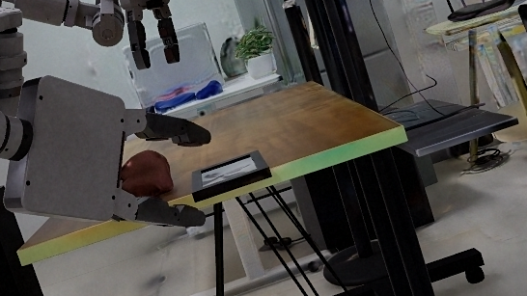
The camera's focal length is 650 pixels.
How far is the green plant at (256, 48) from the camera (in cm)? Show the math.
Actual span ≈ 19.0 cm
Edges: (244, 33), (275, 72)
Span in pixels = √((275 - 244)² + (72 - 33)²) = 50 px
Distance from the camera = focal length × actual span / span in pixels = 650 × 19.0 / 50 = 247.0 cm
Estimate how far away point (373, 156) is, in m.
1.469
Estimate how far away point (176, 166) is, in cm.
127.4
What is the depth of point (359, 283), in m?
2.191
